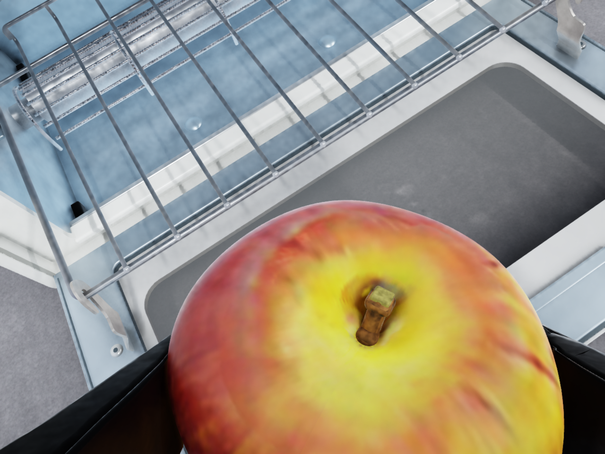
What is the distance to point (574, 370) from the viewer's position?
77mm

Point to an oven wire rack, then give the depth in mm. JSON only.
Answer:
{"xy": [125, 269], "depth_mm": 167}

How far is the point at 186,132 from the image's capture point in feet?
0.875

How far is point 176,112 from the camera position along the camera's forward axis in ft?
0.904

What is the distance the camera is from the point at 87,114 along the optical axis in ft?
0.953

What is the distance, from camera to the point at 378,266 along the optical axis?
0.078 meters

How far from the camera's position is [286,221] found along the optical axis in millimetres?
84

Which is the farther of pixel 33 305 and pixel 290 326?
pixel 33 305

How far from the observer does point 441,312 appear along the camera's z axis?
0.072m

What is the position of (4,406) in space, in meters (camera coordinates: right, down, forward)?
(-0.161, 0.097, 0.236)

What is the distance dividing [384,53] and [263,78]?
10.8cm

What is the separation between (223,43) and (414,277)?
26.6 centimetres

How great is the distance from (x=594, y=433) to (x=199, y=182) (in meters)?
0.200

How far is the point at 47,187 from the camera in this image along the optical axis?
0.235 metres

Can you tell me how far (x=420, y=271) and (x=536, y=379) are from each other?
24mm

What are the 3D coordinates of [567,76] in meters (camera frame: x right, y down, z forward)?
(0.129, -0.073, 0.213)

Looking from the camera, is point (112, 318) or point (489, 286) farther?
point (112, 318)

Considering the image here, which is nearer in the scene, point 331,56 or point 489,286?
point 489,286
